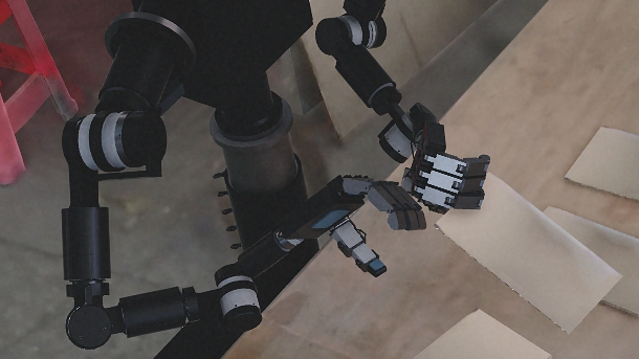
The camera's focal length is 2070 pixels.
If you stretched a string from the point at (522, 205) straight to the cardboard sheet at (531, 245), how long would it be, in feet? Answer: 0.3 ft
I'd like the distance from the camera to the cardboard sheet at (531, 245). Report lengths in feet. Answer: 12.3 ft
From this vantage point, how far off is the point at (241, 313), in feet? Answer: 11.9 ft
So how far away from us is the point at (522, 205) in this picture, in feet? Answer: 12.5 ft
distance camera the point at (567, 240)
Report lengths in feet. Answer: 12.4 ft
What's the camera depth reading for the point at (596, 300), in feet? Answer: 12.2 ft
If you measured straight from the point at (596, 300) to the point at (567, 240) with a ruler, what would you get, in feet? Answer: 0.4 ft
